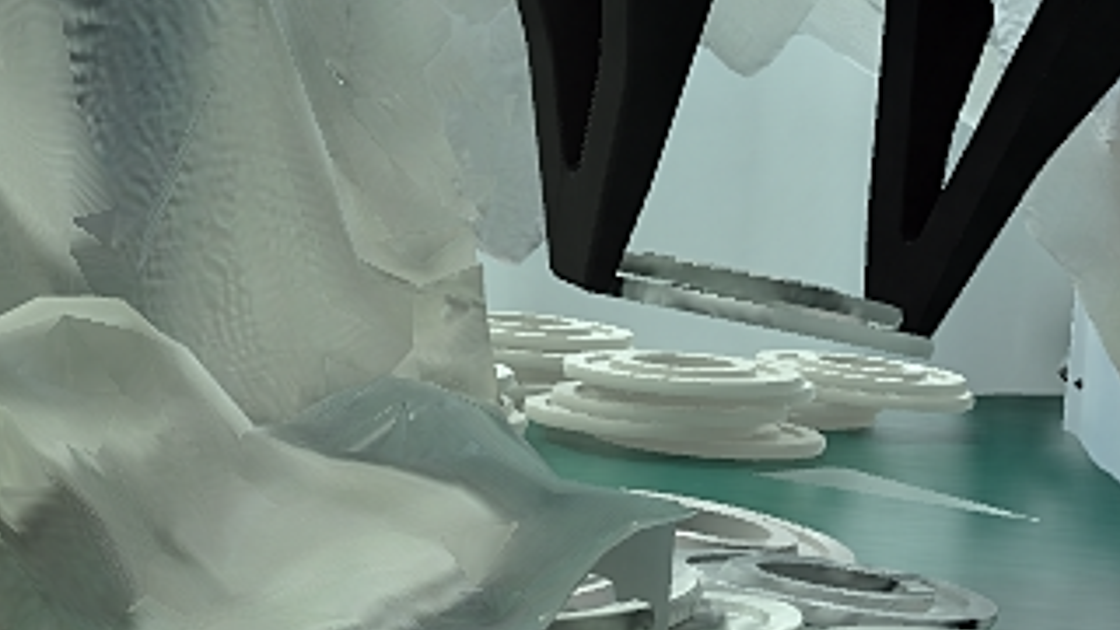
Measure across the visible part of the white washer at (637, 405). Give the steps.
True span ≈ 4.8 cm
Opposite edges: (550, 395), (783, 422)
Span in the image = √((783 - 550)² + (422 - 395)²) = 235 px
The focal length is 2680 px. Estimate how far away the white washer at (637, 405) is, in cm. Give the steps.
Depth = focal length · true span / span in the image = 2680 · 4.8 / 235 = 54.7 cm
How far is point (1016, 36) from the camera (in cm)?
41.0
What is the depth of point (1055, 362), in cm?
70.2
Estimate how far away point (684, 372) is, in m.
0.538
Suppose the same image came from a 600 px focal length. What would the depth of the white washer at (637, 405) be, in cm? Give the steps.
Depth = focal length · true span / span in the image = 600 · 4.8 / 235 = 12.3 cm
